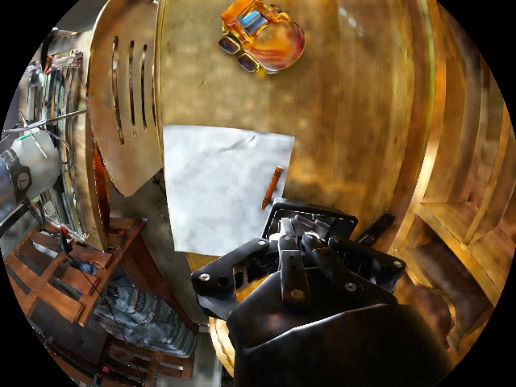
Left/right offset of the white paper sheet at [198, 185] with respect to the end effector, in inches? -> 5.3 in left
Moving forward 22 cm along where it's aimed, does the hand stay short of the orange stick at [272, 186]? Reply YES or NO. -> NO
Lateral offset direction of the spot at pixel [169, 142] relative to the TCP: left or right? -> Left
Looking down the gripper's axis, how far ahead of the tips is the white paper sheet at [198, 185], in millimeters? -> 150 mm
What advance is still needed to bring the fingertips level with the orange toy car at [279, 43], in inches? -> 1.9 in
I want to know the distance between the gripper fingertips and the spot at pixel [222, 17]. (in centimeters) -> 26.1 cm
